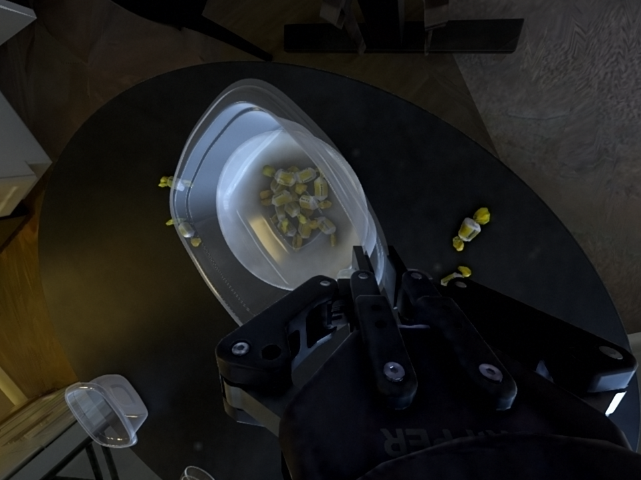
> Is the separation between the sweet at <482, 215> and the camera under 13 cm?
nope
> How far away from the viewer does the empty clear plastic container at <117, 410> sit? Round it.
I'd estimate 56 cm.
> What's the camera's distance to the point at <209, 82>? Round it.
32 cm from the camera.
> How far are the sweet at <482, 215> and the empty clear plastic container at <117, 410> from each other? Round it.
About 75 cm apart.
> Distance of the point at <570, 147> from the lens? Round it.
Maybe 81 cm.
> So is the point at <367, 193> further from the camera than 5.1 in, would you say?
yep
